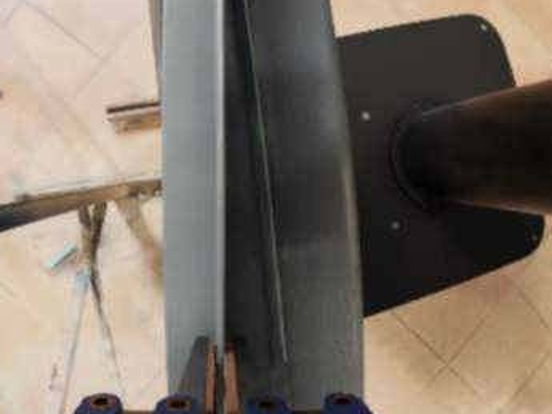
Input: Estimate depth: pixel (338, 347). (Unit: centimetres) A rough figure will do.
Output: Depth: 17 cm.
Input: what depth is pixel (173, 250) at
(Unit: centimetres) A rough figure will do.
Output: About 16 cm from the camera.
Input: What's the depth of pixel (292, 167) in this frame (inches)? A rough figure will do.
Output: It's about 6 in away.
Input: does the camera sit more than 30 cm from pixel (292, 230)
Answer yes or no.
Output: No.
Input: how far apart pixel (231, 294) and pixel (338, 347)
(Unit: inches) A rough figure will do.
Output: Looks like 2 in.
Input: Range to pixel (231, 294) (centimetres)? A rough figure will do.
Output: 17 cm from the camera.
